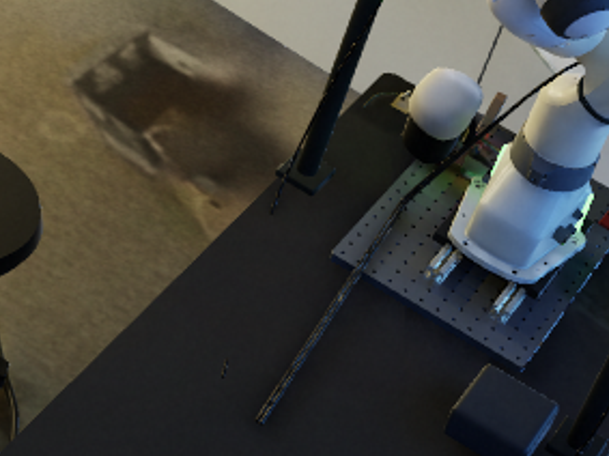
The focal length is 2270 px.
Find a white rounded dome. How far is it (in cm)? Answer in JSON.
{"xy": [455, 106], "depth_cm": 327.2}
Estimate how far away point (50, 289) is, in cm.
418.3
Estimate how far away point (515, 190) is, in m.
3.140
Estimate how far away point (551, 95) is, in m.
3.102
